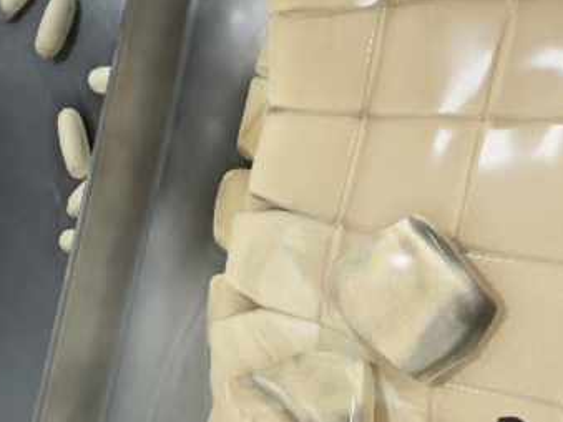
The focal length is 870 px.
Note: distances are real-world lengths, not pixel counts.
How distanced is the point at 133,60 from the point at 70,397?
15.7 cm

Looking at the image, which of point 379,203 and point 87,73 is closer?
point 379,203

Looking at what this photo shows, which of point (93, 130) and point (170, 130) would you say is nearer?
point (170, 130)

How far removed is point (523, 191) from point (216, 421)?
0.146m

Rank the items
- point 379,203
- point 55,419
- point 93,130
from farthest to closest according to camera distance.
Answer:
1. point 93,130
2. point 55,419
3. point 379,203

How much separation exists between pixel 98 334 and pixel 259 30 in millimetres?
158

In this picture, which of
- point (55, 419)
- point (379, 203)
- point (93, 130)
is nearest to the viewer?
point (379, 203)

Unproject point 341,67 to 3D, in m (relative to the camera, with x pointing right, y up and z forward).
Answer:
(0.022, 0.052, 0.314)

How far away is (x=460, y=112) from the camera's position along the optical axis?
0.920 feet

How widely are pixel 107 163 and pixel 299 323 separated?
12.9 centimetres

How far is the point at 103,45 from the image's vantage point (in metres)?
0.860

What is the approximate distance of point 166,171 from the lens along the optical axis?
1.324 feet

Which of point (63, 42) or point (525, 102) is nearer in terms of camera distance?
point (525, 102)

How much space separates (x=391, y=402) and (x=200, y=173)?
15.3 centimetres

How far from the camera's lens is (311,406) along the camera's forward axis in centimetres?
29.0

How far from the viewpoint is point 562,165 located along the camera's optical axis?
0.260m

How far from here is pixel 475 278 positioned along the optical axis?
0.871 feet

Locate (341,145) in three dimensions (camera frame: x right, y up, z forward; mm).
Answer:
(21, 24, 311)

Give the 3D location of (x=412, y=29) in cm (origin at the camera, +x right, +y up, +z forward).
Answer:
(4.5, 6.2, 29.5)

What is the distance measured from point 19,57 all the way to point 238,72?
2.000 feet

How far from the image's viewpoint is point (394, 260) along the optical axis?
0.275m

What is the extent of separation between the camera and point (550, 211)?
26.1 centimetres

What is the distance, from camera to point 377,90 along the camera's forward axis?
303mm
